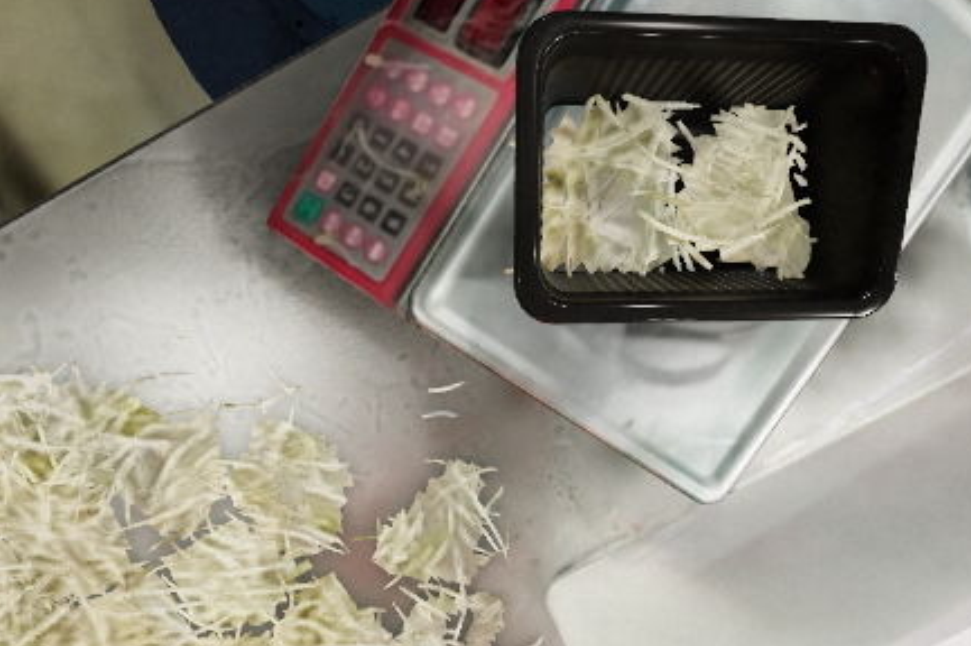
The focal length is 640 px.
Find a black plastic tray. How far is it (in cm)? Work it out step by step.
Location: (815, 61)
Opposite edges: (513, 165), (912, 174)
Apparent span = sqrt((912 - 513)^2 + (174 - 165)^2) = 399 px
Real span ≈ 18.3 cm
Depth = focal length * real span / apparent span = 640 * 18.3 / 399 = 29.4 cm
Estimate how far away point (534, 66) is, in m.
0.258
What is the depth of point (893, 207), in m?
0.290
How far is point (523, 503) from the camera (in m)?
0.471
